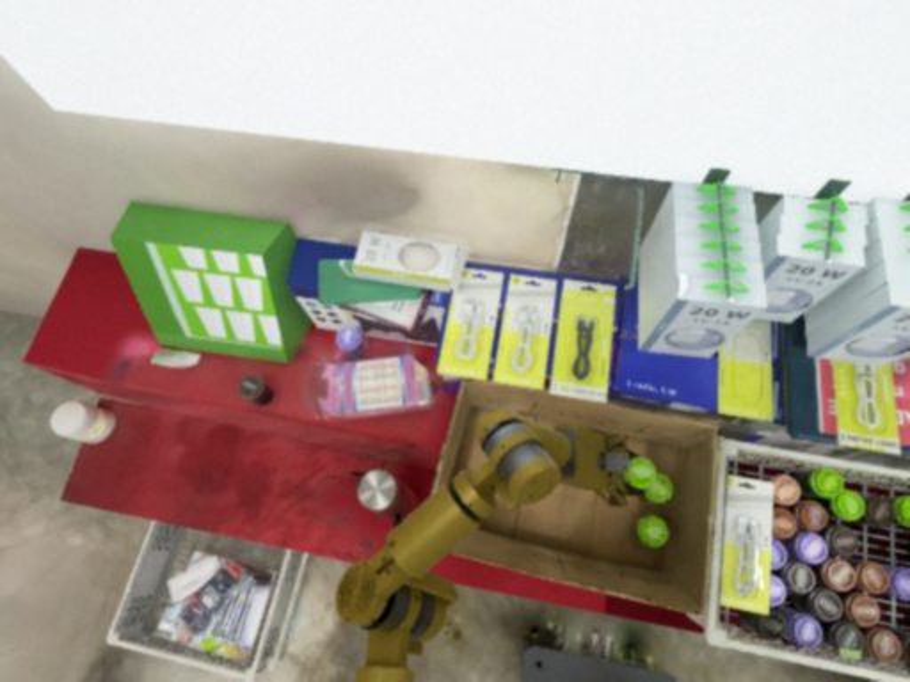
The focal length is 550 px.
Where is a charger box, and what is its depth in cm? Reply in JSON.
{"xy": [845, 214], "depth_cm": 66.1}
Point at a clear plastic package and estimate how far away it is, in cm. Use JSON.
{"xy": [404, 388], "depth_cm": 110.5}
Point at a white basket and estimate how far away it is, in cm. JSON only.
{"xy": [196, 633], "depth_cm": 164.4}
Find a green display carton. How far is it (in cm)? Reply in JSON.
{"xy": [191, 267], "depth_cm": 101.6}
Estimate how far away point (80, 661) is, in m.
1.685
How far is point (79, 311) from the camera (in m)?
1.244
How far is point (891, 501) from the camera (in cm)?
95.4
